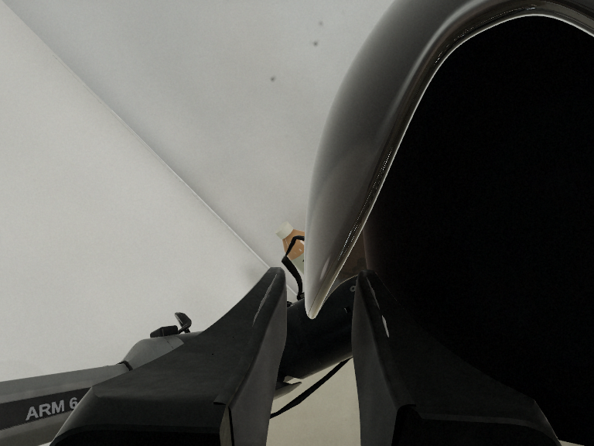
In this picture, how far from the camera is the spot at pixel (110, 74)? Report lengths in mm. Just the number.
743
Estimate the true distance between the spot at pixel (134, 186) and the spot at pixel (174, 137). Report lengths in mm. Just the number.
119
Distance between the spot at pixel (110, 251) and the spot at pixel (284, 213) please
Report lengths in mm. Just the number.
313
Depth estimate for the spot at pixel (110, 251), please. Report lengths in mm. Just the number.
692
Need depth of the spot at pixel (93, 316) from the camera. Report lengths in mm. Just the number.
637
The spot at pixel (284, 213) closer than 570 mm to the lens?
No.
